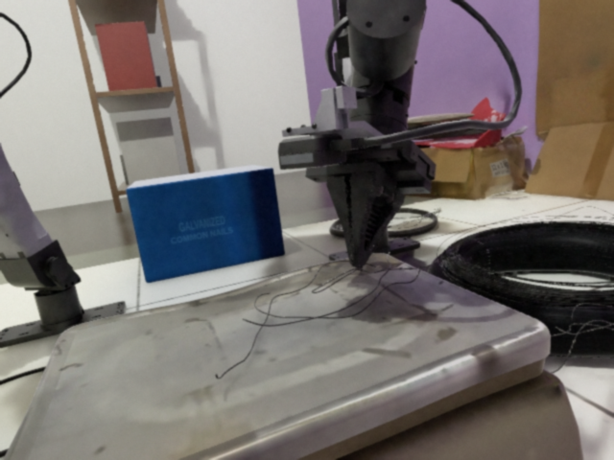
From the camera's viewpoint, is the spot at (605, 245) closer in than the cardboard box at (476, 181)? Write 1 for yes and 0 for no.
1

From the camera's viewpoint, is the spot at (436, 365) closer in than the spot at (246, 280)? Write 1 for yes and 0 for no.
1

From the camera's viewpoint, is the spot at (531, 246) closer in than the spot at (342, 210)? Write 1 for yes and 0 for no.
0

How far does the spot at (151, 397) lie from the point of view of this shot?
The camera is 10.3 inches from the spot at (151, 397).

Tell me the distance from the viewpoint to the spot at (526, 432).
Roughly 10.3 inches from the viewpoint.

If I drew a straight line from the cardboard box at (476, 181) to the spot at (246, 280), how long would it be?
Around 34.3 inches, point to point.

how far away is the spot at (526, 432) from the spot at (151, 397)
~9.3 inches

